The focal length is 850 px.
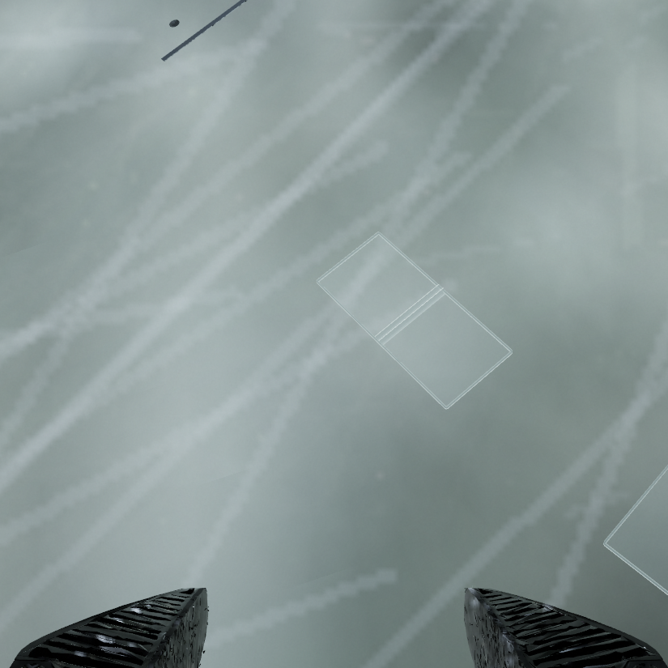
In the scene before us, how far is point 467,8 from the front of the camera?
1.902ft

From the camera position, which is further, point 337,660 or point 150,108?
point 150,108

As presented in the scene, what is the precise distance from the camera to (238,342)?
18.83 inches

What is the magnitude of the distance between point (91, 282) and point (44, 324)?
0.123ft

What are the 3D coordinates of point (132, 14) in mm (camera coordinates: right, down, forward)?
(-154, -243, 645)

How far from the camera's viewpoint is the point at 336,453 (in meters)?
0.433

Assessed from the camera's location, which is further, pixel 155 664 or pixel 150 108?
pixel 150 108

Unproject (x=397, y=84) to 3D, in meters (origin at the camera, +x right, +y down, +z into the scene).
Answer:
(0.042, -0.164, 0.556)

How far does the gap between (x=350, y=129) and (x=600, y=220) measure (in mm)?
169

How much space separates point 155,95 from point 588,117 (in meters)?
0.293

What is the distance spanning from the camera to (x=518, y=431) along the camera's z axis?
0.421 metres

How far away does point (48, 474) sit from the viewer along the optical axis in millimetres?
458

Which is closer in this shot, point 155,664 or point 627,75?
point 155,664

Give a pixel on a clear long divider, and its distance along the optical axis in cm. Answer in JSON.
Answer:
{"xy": [414, 338], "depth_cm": 45.5}

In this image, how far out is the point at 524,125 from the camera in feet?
1.701

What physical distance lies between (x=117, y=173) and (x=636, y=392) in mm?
354

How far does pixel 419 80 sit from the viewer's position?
554 mm

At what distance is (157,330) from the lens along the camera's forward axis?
49.3 centimetres
